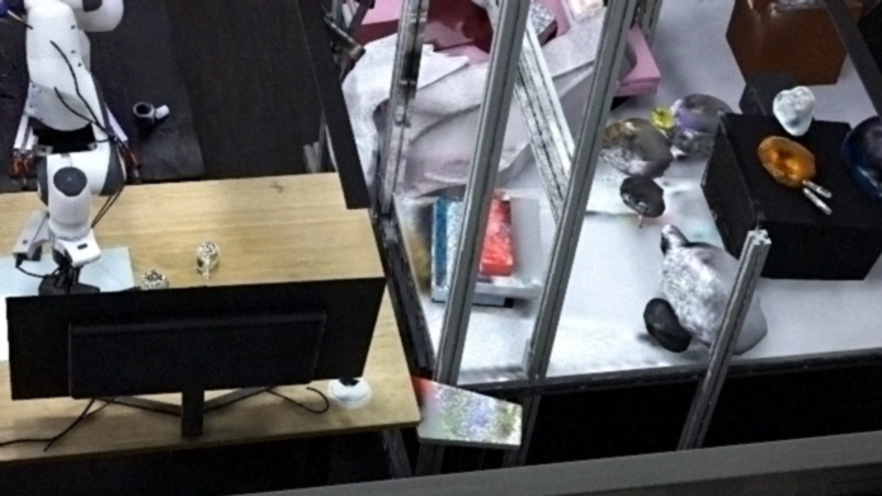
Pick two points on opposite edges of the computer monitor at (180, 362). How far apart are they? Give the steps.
Physical size ≈ 72.8 cm
Edge pixels: (10, 372), (369, 351)
Size in pixels = √((369 - 10)² + (372 - 351)²) = 360 px
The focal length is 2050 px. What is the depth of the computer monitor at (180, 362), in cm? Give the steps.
Distance = focal length × physical size / size in pixels = 2050 × 72.8 / 360 = 414.6 cm
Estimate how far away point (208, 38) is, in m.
6.247
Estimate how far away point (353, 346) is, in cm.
424.0
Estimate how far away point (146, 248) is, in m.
4.632
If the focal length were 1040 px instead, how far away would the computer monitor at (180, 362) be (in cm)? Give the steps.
Distance = focal length × physical size / size in pixels = 1040 × 72.8 / 360 = 210.3 cm
